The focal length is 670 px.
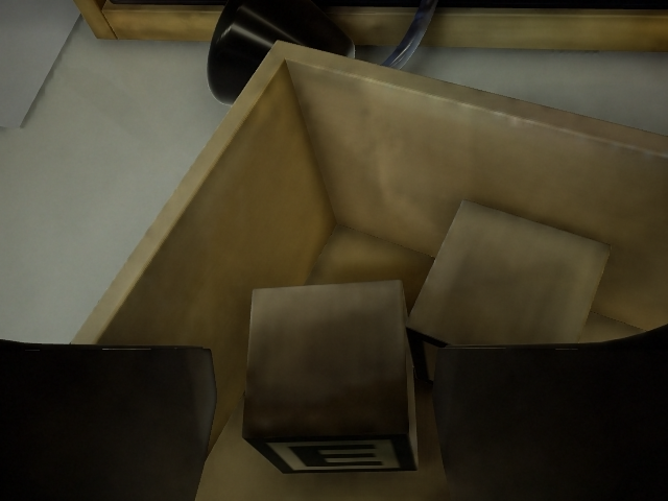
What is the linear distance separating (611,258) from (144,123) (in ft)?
0.461

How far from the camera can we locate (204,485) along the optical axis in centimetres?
14.4

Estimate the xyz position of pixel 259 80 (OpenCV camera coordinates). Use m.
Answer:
(-0.013, -0.030, 0.119)

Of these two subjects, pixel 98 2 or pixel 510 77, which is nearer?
pixel 510 77

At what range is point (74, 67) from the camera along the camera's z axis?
222 millimetres

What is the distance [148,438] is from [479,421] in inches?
1.54

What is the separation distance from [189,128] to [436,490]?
12.4cm

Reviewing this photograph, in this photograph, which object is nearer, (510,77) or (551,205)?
(551,205)

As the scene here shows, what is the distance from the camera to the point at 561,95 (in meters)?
0.184

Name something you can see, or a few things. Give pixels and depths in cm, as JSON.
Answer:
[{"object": "letter cube", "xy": [313, 376], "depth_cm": 11.9}]

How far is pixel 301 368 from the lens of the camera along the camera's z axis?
12.0 cm

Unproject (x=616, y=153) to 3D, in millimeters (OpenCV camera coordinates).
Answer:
(43, -15, 102)

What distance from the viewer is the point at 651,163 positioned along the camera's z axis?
10.1 centimetres

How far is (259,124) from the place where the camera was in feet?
0.395

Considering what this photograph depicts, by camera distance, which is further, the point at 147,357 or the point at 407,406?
the point at 407,406

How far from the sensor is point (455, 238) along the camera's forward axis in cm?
12.8

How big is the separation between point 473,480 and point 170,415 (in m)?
0.039

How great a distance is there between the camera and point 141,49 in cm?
22.1
